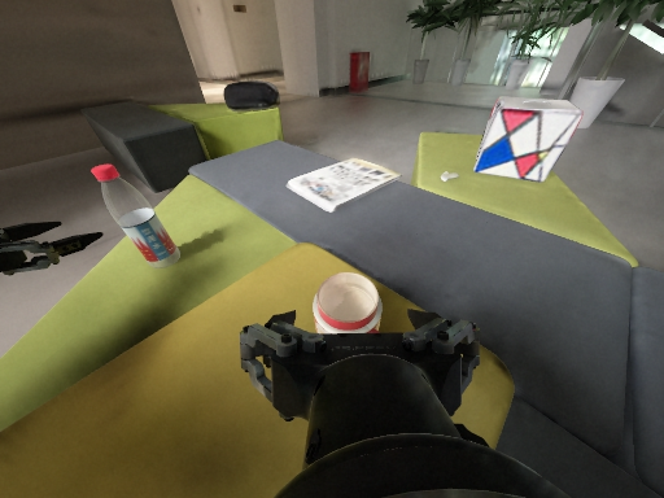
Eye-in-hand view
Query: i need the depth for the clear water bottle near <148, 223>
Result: Its depth is about 46.9 cm.
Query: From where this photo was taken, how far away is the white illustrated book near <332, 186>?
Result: Looks like 78.9 cm.
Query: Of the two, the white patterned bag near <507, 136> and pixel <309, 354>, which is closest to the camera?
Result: Pixel <309, 354>, it seems.
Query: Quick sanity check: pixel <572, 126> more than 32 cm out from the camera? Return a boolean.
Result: true
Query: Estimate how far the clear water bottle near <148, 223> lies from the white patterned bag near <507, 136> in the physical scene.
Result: Estimated: 101.3 cm.
